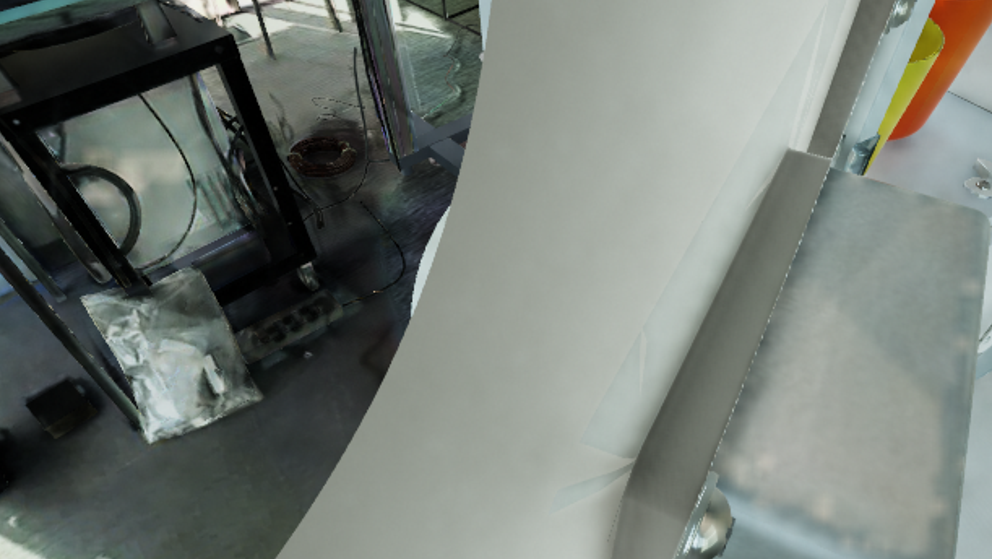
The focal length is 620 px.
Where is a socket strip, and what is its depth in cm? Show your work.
Location: (276, 335)
Edges: (240, 349), (337, 301)
Apparent size = sqrt((337 - 240)^2 + (349 - 301)^2) = 108 px
True size: about 28.3 cm
Depth = focal length * true size / apparent size = 620 * 28.3 / 108 = 162.5 cm
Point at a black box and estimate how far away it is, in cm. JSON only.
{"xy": [62, 400], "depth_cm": 154.4}
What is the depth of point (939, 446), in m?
0.08
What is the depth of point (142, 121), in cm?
134.9
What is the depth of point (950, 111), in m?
0.39
